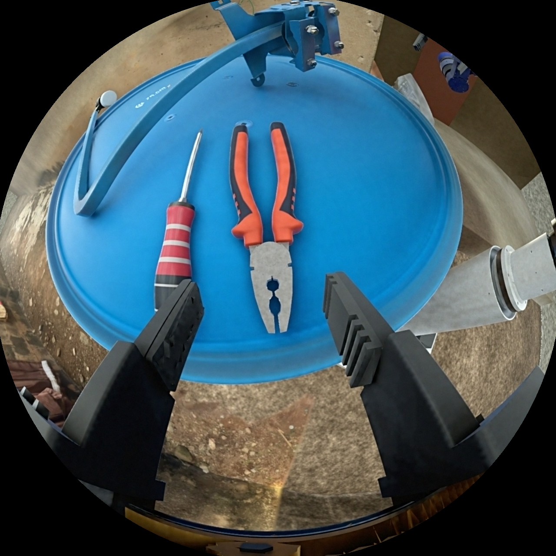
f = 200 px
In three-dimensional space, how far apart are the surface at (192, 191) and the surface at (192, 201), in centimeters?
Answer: Close to 1.1 centimeters.
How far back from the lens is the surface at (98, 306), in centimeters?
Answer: Approximately 14.9 centimeters.
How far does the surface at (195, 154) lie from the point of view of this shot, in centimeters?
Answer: Looks like 14.4 centimeters.
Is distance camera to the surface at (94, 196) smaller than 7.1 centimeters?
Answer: No
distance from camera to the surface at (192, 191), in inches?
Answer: It's roughly 5.9 inches from the lens.
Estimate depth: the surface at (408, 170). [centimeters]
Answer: The surface at (408, 170) sits about 17.0 centimeters away.
